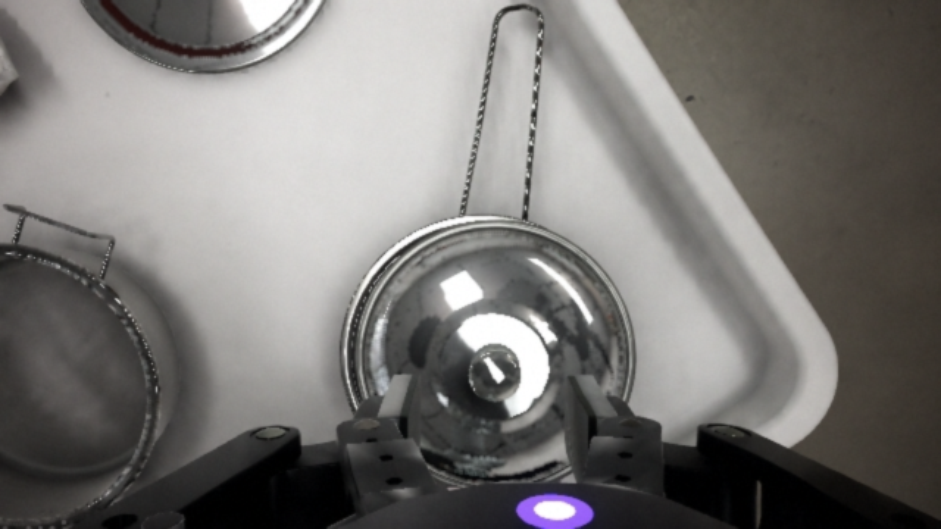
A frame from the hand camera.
### Is the target, the surface at x=280, y=288, left or right of where the fingers are?
Left for the surface at x=280, y=288.

### Quick one: depth of the surface at x=760, y=375 in inches? Round it.
Roughly 11 inches.

### Between the small silver pan at pixel x=347, y=356 and the surface at x=330, y=337, which lies closer to the gripper fingers?
The small silver pan at pixel x=347, y=356 is the nearer one.

### In the image seen by the wrist camera, must the arm shift upward or downward to aim at the surface at x=280, y=288?
The gripper should go up.

### lateral delta fingertips to the surface at x=760, y=375
Measure in inches. Round it.
It's 4 inches to the right.

